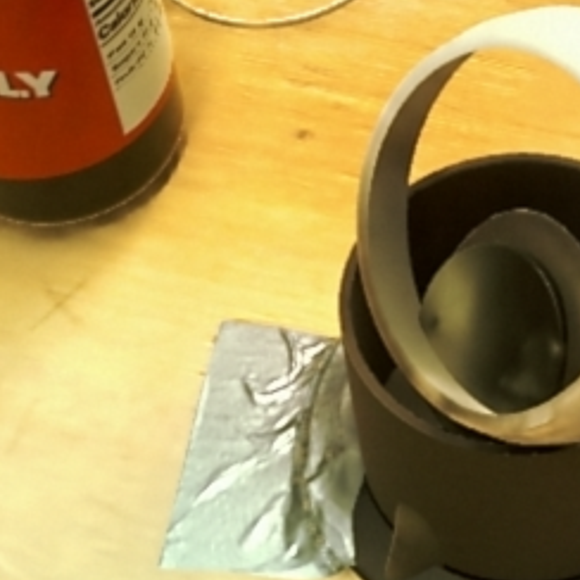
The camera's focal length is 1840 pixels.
dist the ring near [538, 331] to the jar near [13, 27]: 151 mm
d(point [124, 207], point [341, 148]): 63 mm
3D dist point [357, 86] to point [357, 398]: 145 mm
point [322, 219] distance from point [101, 400]: 78 mm
